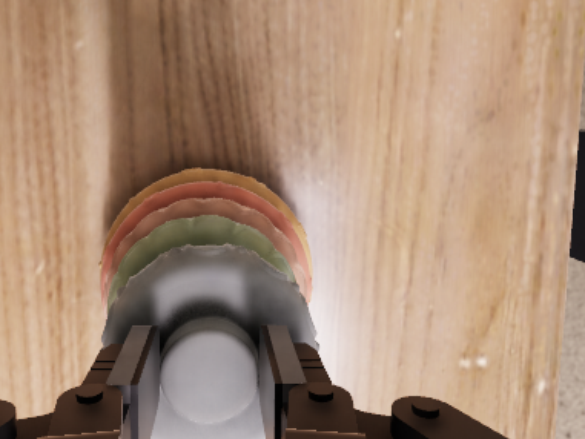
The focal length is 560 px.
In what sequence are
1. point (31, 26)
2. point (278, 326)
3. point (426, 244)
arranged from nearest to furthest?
point (278, 326), point (31, 26), point (426, 244)

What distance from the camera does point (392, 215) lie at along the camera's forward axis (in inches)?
10.42

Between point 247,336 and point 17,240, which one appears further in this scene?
point 17,240

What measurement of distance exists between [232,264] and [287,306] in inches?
0.74

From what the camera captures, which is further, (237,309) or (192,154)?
(192,154)

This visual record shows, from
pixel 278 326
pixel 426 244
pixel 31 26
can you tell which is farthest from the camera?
pixel 426 244

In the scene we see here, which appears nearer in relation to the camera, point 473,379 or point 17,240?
point 17,240

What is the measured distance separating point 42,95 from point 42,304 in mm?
95

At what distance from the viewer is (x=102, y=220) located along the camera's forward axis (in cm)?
24.8

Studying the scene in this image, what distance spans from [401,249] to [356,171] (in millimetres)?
42

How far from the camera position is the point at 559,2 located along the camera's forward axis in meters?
0.26

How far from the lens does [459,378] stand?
0.28m

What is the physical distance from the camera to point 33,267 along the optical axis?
248 millimetres

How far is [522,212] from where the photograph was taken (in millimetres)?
272

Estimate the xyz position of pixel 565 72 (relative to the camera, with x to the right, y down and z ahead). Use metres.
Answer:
(0.122, -0.067, 0.263)

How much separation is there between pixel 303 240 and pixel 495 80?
11.3 cm

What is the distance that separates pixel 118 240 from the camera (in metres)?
0.22

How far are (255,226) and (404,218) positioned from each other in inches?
3.52

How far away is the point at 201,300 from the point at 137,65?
0.13 metres

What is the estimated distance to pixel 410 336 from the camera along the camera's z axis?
276mm

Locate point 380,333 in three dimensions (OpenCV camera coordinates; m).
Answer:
(0.040, 0.053, 0.274)

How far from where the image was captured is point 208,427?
0.16 metres

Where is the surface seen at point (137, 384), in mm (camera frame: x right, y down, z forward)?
(-31, 33, 113)
